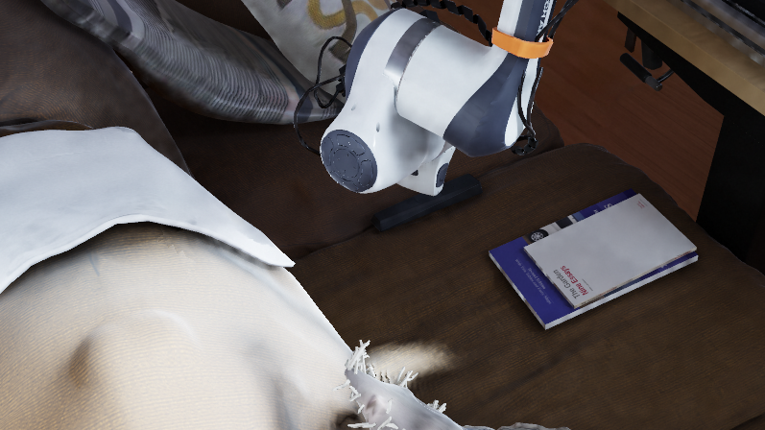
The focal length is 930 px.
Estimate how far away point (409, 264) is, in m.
1.328
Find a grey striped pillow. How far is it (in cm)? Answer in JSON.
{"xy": [252, 83], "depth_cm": 147.4}
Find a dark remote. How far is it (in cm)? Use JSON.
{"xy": [467, 181], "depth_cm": 141.9}
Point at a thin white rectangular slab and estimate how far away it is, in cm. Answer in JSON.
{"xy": [626, 253], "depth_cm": 124.4}
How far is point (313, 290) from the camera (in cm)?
132.6
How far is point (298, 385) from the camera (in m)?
0.819
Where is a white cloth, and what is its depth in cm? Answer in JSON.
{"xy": [55, 180], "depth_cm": 92.4}
